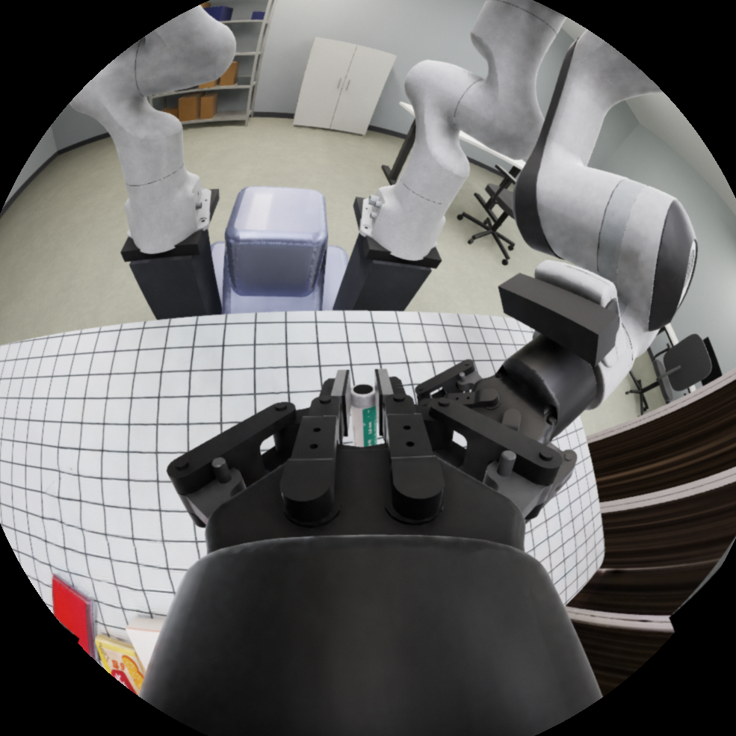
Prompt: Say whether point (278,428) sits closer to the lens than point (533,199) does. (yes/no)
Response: Yes

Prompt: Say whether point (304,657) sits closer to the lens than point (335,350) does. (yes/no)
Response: Yes

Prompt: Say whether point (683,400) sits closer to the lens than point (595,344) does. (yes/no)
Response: No

